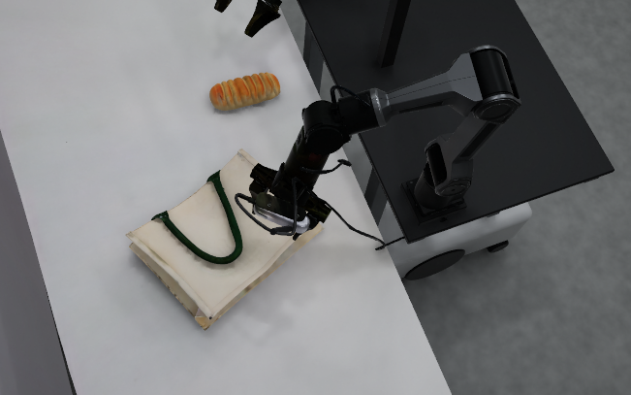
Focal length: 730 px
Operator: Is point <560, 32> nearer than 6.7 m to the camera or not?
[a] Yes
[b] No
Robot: [a] Yes
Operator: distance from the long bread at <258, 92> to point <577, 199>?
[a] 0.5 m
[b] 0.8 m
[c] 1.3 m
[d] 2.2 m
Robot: [c] 1.3 m
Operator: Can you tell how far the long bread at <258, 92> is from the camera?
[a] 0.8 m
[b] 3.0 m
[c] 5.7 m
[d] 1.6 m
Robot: [d] 1.6 m
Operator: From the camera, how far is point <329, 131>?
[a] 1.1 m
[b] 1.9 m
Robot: [a] 1.1 m
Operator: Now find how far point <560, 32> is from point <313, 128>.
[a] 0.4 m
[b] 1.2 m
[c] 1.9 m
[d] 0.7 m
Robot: [c] 1.9 m
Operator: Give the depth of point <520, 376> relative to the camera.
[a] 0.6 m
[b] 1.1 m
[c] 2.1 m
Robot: [c] 2.1 m
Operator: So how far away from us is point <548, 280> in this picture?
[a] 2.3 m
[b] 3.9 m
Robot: [a] 2.3 m
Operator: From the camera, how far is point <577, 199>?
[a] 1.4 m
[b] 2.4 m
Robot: [b] 2.4 m
